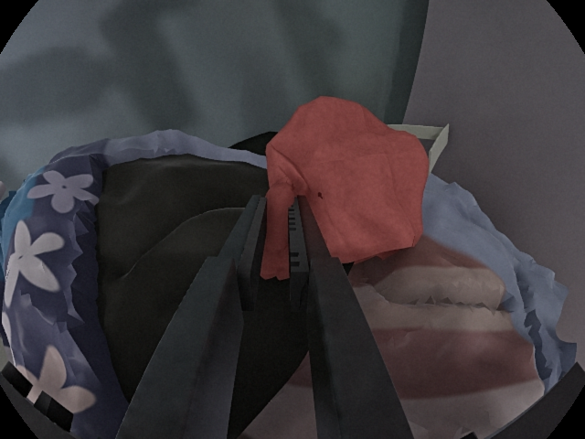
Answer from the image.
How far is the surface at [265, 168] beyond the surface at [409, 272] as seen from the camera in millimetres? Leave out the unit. 82
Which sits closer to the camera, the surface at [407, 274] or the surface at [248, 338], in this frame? surface at [248, 338]
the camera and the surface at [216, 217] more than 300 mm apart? No.
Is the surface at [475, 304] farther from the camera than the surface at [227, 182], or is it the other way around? surface at [227, 182]
